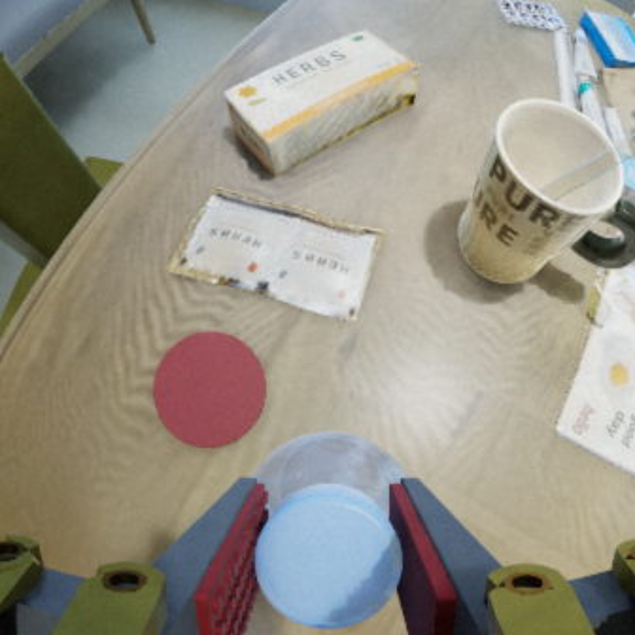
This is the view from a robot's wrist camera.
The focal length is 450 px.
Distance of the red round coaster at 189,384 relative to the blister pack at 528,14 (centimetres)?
59.6 cm.
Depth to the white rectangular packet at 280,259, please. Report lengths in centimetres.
34.9 cm.
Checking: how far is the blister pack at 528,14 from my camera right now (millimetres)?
467 mm.
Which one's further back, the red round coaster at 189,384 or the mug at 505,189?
The red round coaster.
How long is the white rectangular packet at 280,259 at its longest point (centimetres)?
15.6 cm.
